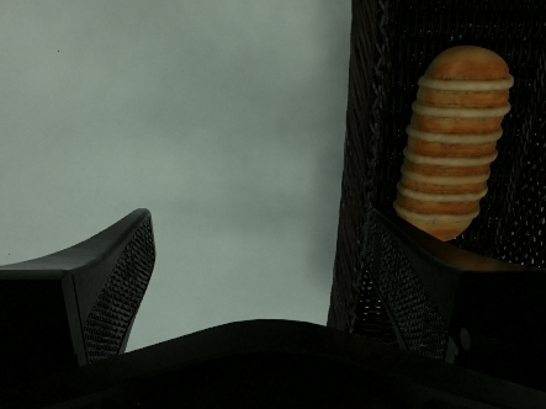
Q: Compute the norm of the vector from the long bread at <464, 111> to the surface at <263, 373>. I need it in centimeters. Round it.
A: around 27 centimeters
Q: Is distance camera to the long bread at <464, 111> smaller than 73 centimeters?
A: yes
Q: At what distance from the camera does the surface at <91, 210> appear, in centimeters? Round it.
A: around 37 centimeters
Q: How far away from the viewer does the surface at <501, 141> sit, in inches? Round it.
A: around 14 inches
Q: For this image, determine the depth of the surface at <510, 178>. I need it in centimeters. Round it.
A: around 36 centimeters
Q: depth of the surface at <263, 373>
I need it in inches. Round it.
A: around 3 inches
